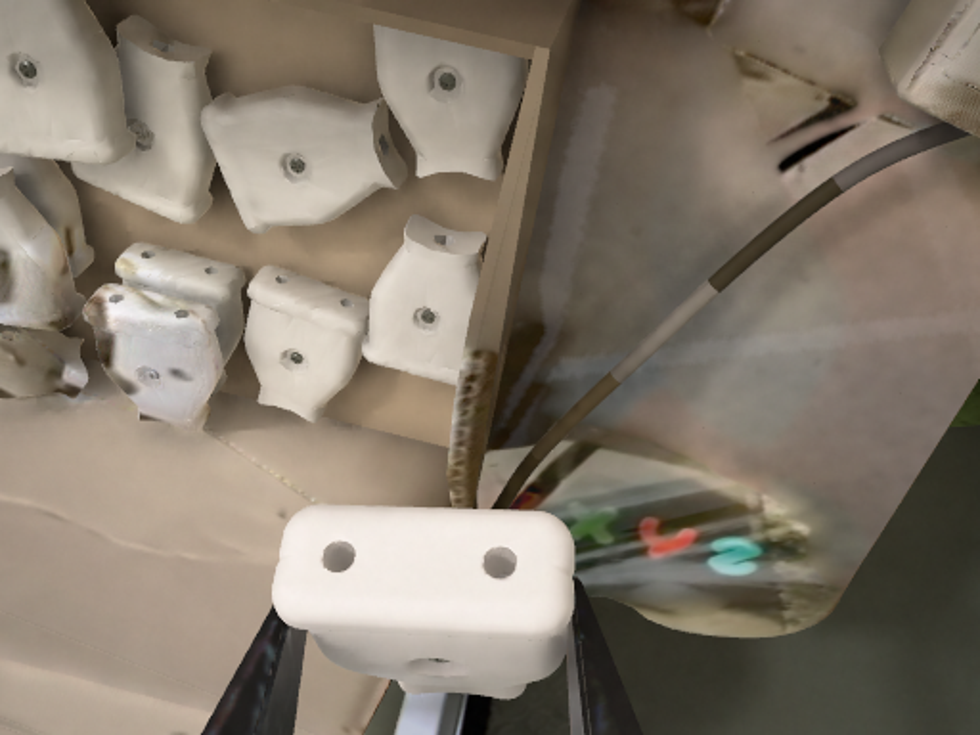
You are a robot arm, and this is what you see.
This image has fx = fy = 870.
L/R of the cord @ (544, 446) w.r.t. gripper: right
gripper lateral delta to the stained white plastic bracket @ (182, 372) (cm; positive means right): -8
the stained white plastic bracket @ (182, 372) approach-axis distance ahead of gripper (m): 0.12
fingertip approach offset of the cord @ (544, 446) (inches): 4
